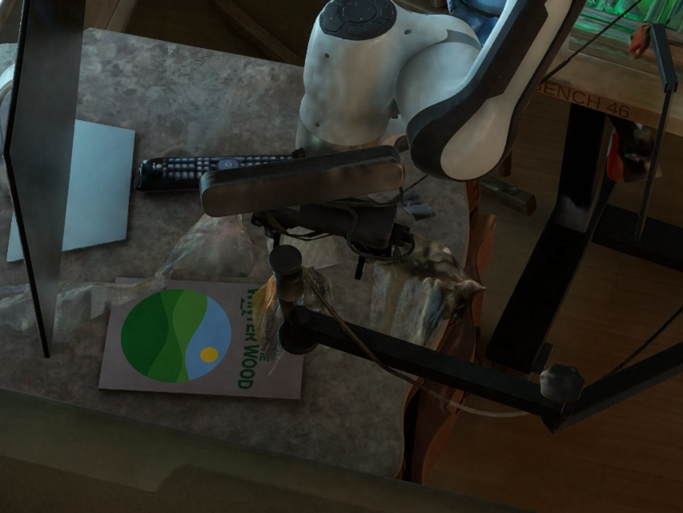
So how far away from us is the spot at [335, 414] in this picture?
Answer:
1.79 meters
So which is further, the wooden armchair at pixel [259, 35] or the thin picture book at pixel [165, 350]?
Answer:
the wooden armchair
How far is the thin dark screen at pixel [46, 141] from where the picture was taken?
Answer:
1.65 meters
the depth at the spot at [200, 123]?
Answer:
2.03 meters
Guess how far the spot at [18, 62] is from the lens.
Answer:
1.49 meters
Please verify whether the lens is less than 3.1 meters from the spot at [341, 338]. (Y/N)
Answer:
Y
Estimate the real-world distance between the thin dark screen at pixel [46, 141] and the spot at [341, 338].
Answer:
0.44 meters
